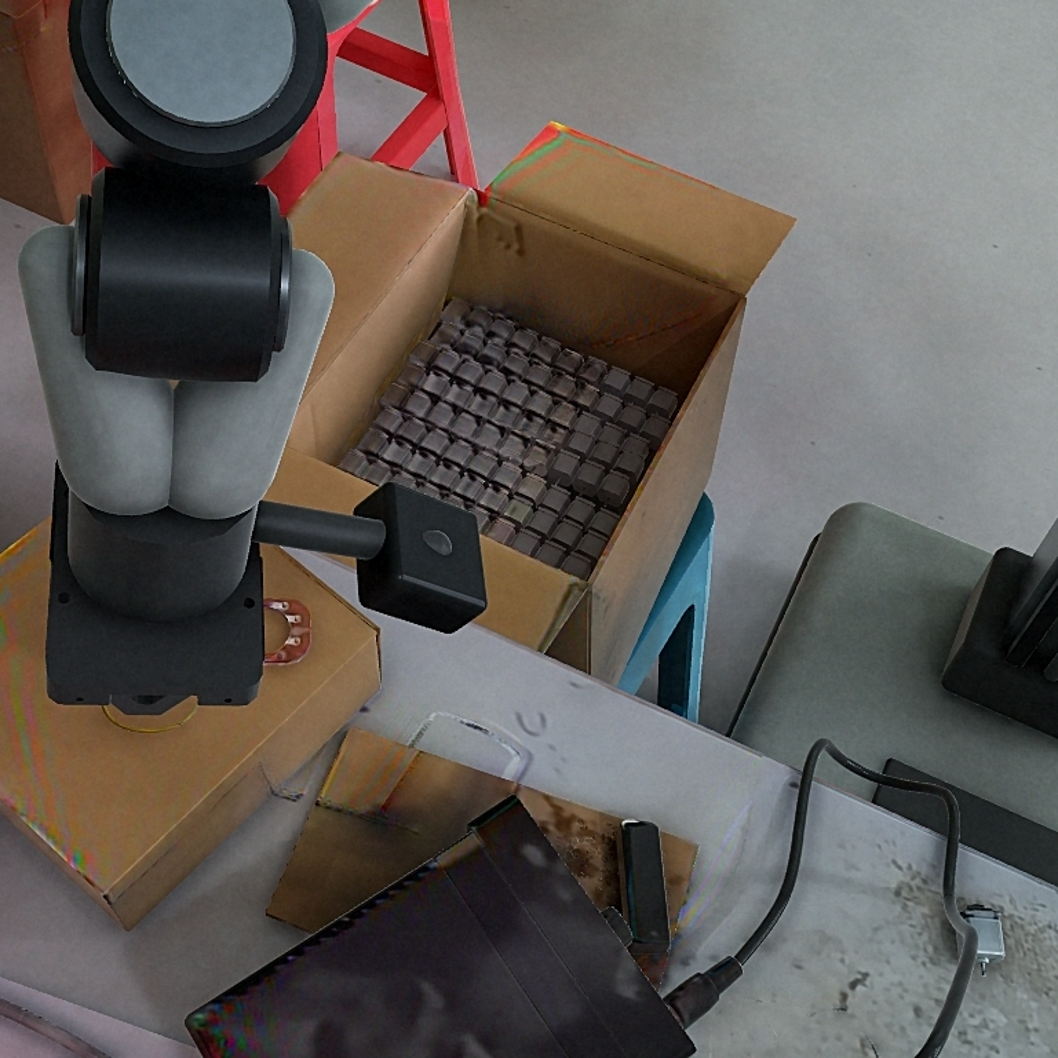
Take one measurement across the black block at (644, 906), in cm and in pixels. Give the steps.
Actual size: about 5.6 cm
Edge pixels: (635, 819), (649, 954)
Size in pixels = sqrt((649 - 635)^2 + (954 - 819)^2) = 136 px
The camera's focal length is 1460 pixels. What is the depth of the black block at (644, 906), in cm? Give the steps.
Depth = focal length * actual size / size in pixels = 1460 * 5.6 / 136 = 60.1 cm
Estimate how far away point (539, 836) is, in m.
0.546
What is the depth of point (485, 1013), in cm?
51.3
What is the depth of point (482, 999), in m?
0.515
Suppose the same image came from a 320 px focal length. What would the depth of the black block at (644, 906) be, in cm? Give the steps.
Depth = focal length * actual size / size in pixels = 320 * 5.6 / 136 = 13.2 cm
